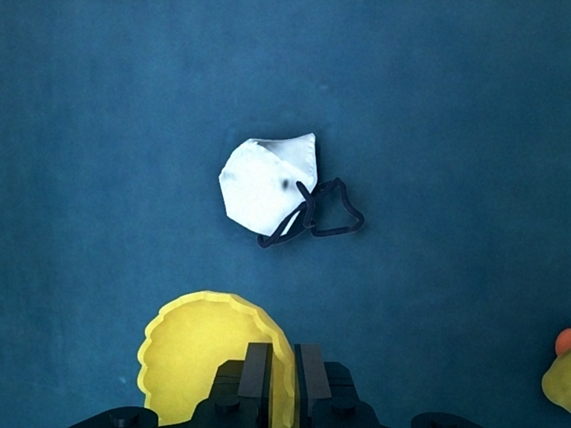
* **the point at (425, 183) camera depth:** 25cm.
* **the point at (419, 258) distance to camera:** 25cm.
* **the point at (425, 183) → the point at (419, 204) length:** 1cm.
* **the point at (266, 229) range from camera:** 25cm.
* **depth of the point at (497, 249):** 24cm.
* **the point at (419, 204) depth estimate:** 25cm.
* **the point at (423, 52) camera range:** 24cm.
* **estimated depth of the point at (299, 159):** 24cm.
